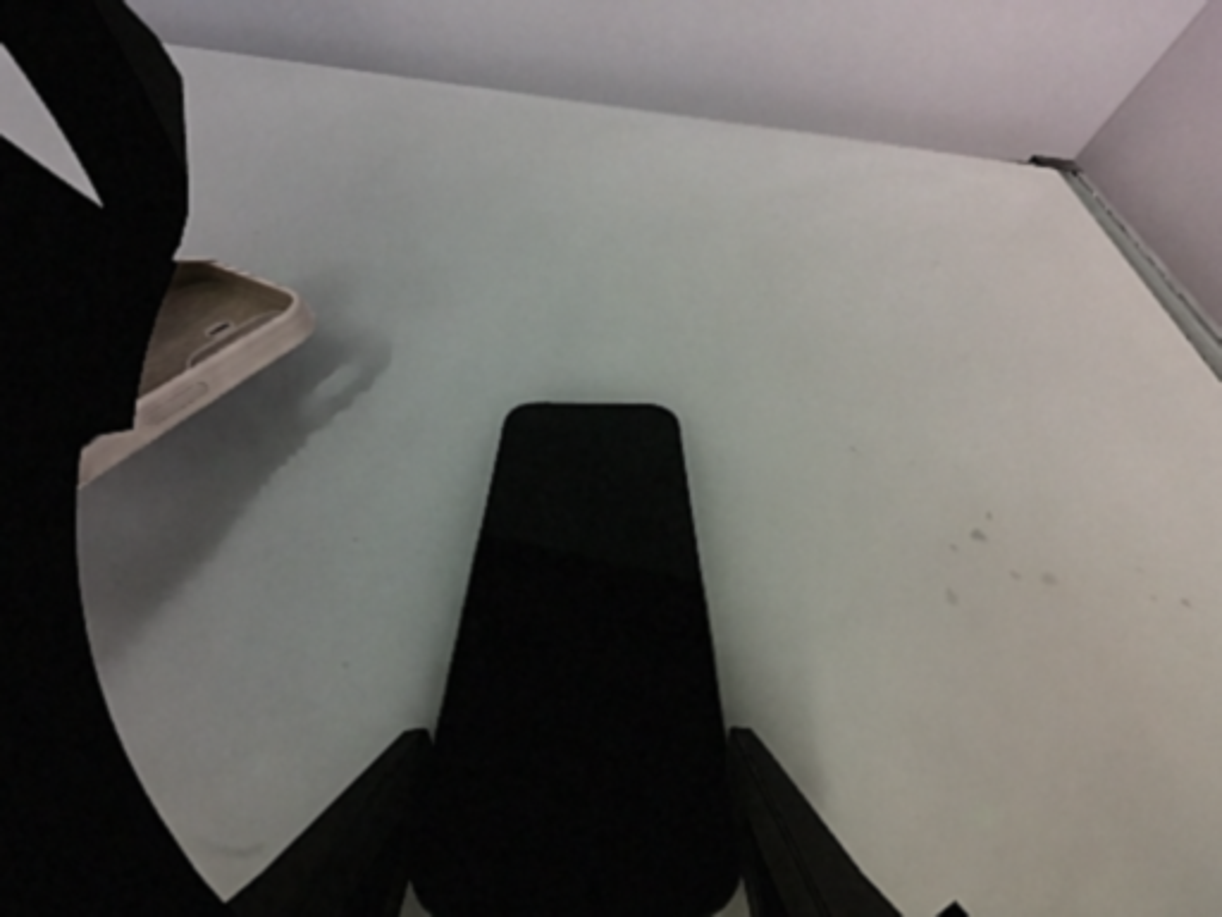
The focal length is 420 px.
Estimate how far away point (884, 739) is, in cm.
13.1
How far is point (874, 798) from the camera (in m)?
0.123
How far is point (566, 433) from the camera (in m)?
0.162
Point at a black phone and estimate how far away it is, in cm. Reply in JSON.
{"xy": [597, 677], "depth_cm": 10.9}
